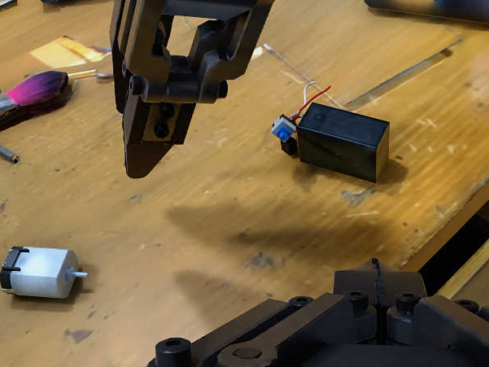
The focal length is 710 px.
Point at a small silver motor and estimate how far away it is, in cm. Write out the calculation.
Location: (34, 265)
Opposite edges: (1, 269), (88, 275)
Apparent size = √((88 − 1)² + (275 − 269)²) = 87 px
True size ≈ 3.5 cm
Distance from the camera = focal length × true size / apparent size = 710 × 3.5 / 87 = 28.6 cm
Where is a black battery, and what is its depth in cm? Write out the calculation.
Location: (348, 146)
Opposite edges: (296, 112), (383, 166)
Apparent size = √((383 − 296)² + (166 − 112)²) = 102 px
True size ≈ 4.8 cm
Distance from the camera = focal length × true size / apparent size = 710 × 4.8 / 102 = 33.4 cm
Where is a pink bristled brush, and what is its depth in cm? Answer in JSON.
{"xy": [40, 85], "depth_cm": 37.4}
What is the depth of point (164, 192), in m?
0.333
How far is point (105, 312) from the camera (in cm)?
29.0
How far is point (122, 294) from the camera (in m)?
0.295
